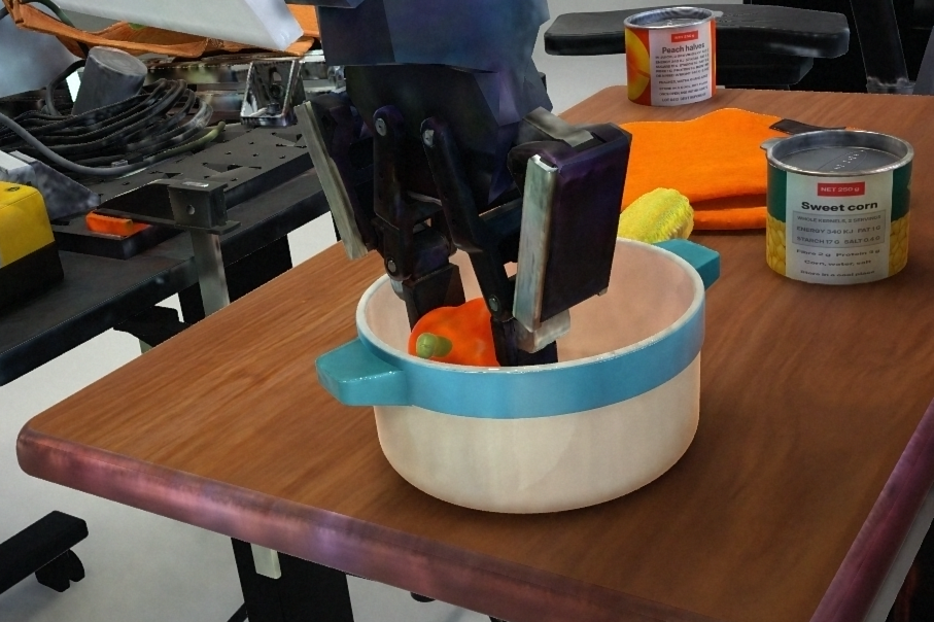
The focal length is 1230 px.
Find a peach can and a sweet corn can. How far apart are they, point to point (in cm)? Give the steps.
Peach can: pixel (662, 71), depth ≈ 87.3 cm
Sweet corn can: pixel (846, 238), depth ≈ 55.4 cm
Gap in the image plane ≈ 14.3 cm
Depth gap = 87.3 - 55.4 = 31.9 cm
Distance = sqrt(gap in the image plane^2 + depth gap^2) = sqrt(14.3^2 + 31.9^2) = 35.0 cm
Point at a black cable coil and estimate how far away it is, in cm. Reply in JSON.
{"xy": [152, 109], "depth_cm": 87.2}
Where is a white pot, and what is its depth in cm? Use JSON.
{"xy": [616, 422], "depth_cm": 40.0}
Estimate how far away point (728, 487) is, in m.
0.42
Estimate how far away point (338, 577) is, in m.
1.02
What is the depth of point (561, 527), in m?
0.41
